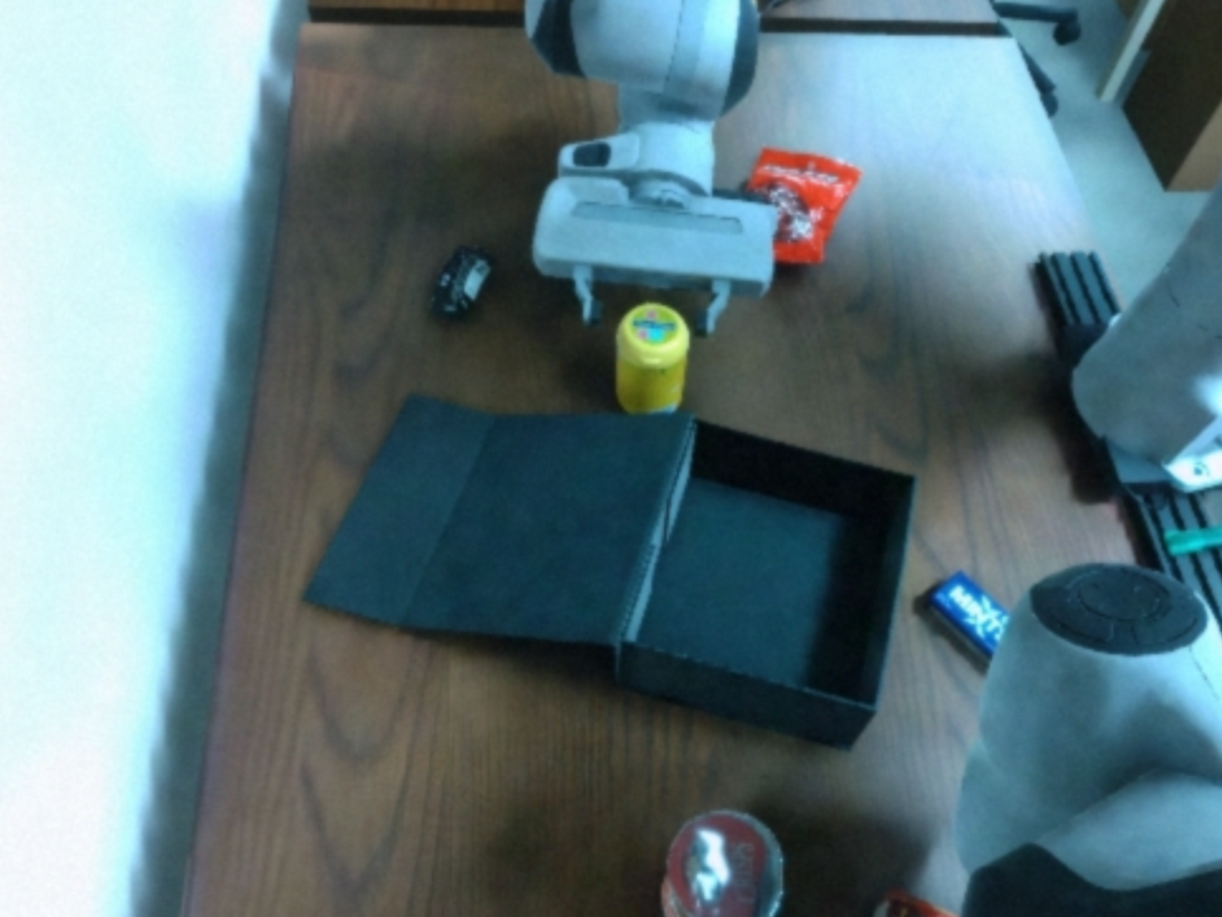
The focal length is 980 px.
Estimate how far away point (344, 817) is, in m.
0.66
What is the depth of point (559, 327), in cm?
89.5
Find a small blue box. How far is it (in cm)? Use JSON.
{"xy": [968, 597], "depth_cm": 77.4}
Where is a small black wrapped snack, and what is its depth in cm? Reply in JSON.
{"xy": [445, 304], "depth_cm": 87.7}
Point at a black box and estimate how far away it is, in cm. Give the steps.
Location: (741, 526)
Opposite edges: (369, 470), (896, 618)
Apparent size = √((896 - 369)² + (618 - 470)²) = 547 px
Real size ≈ 43.3 cm
Distance from the camera = focal length · real size / apparent size = 980 · 43.3 / 547 = 77.6 cm
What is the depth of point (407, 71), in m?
1.05
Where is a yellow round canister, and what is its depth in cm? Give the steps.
Location: (655, 329)
Opposite edges: (619, 358), (686, 358)
Apparent size = 686 - 619 = 67 px
Real size ≈ 5.4 cm
Distance from the camera = focal length · real size / apparent size = 980 · 5.4 / 67 = 79.0 cm
